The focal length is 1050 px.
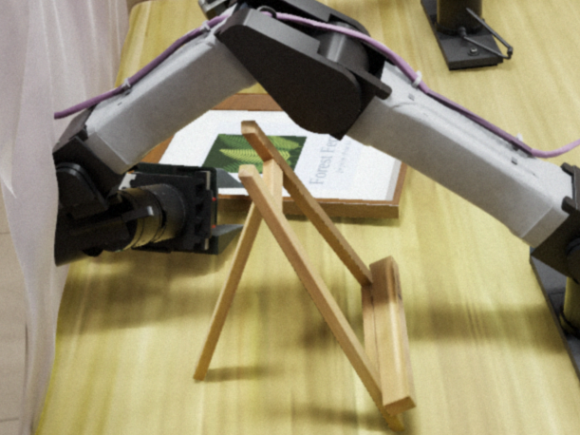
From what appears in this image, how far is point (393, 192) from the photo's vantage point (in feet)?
3.740

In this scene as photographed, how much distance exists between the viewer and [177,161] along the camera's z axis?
1.267 meters

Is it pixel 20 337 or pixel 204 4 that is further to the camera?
pixel 20 337

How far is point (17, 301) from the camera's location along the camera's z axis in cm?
225.2

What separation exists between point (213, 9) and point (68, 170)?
53.8 centimetres

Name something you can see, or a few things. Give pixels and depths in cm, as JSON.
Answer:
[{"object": "light wooden easel", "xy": [386, 363], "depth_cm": 90.4}]

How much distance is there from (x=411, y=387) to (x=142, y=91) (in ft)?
1.106

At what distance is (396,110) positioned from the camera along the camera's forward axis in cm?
84.0

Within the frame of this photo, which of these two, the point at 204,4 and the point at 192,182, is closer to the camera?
the point at 192,182

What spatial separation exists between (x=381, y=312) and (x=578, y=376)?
18.3cm

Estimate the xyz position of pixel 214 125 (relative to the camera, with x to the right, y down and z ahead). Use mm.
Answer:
(-96, -116, 1329)

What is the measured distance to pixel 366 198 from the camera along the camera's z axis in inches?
45.73

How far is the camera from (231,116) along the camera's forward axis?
134.5 centimetres

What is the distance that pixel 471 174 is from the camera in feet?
2.850

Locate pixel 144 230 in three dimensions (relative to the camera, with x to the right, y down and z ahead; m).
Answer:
(-0.137, 0.012, 0.988)

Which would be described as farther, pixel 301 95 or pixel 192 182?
pixel 192 182

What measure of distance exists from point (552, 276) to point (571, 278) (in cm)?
9.1

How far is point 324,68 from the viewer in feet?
2.664
